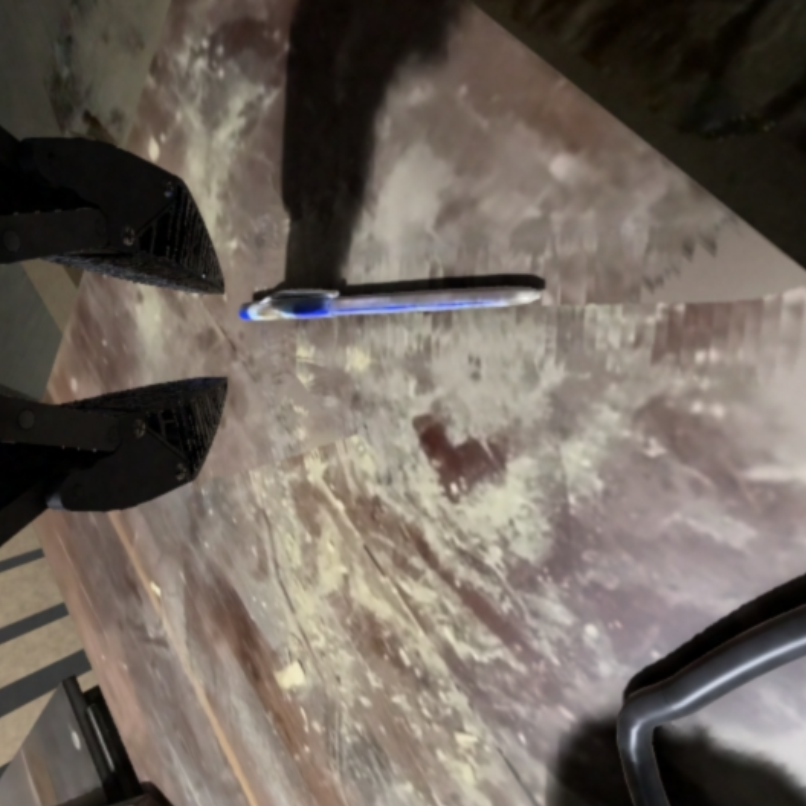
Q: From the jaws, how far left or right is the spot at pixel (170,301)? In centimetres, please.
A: left 7 cm
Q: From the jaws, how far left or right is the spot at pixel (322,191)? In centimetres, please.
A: right 3 cm
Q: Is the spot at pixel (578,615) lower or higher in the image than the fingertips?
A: lower
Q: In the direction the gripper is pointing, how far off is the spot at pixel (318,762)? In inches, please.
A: around 2 in
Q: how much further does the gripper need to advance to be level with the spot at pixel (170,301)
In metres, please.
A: around 0.10 m
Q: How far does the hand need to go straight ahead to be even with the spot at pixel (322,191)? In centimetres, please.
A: around 3 cm
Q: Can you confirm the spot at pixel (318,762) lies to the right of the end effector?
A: yes
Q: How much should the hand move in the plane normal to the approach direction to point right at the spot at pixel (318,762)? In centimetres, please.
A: right 3 cm and down 22 cm
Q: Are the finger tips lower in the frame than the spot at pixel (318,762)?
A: no
